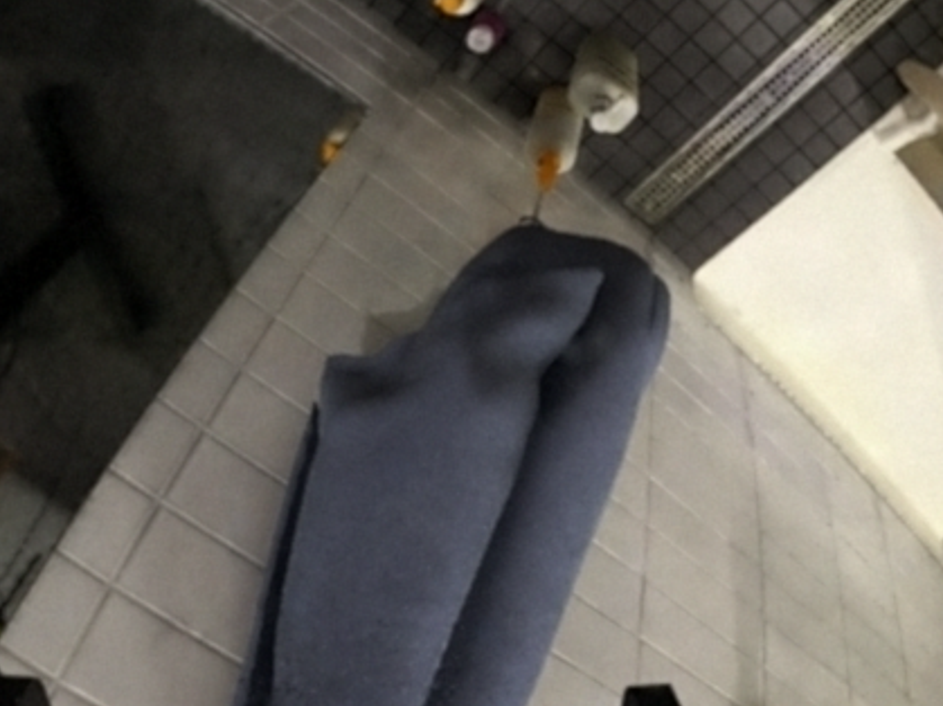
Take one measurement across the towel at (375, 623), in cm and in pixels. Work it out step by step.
Real span ≈ 18.3 cm
Edge pixels: (263, 582), (536, 683)
Span in pixels = √((536 − 263)² + (683 − 582)²) = 291 px
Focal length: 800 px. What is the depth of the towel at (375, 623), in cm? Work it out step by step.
Distance = focal length × real span ÷ span in pixels = 800 × 18.3 ÷ 291 = 50.3 cm
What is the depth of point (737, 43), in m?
1.026
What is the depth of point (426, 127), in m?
1.038
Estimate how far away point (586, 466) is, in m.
0.542
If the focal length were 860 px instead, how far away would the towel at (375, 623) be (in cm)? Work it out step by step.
Distance = focal length × real span ÷ span in pixels = 860 × 18.3 ÷ 291 = 54.1 cm
